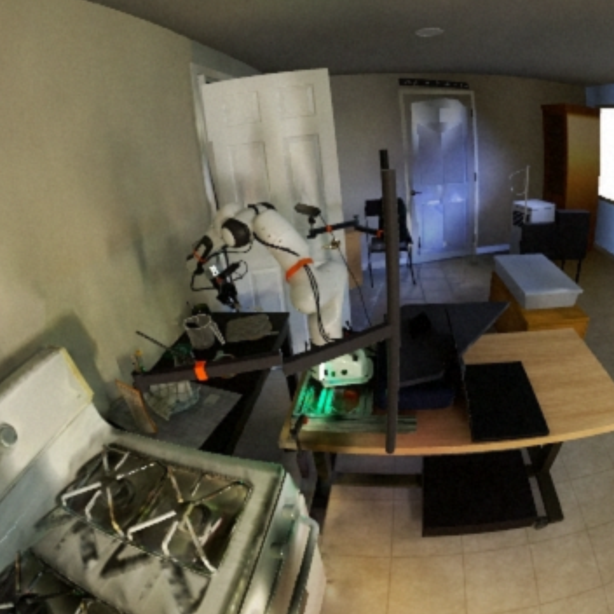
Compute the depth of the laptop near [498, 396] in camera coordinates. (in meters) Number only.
1.01
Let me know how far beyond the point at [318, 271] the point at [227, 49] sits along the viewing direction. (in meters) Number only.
0.81
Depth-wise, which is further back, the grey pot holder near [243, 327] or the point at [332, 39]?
point at [332, 39]
